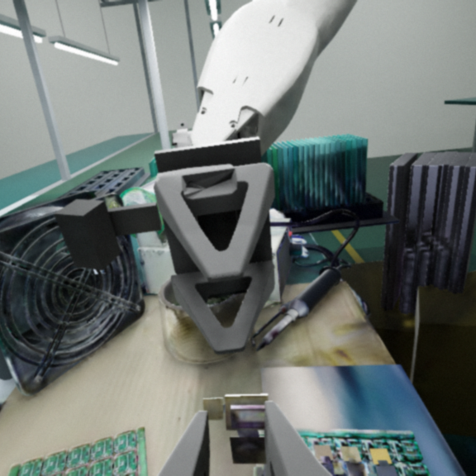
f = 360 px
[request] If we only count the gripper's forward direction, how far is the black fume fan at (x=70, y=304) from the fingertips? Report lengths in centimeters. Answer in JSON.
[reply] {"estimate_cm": 23.6}
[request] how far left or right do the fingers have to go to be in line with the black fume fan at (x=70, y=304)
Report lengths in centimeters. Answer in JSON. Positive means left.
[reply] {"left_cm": 16.0}
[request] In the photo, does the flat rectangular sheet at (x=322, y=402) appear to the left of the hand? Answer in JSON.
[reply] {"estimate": false}
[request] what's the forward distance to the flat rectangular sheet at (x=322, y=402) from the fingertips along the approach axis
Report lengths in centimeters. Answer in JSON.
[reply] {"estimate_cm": 16.0}
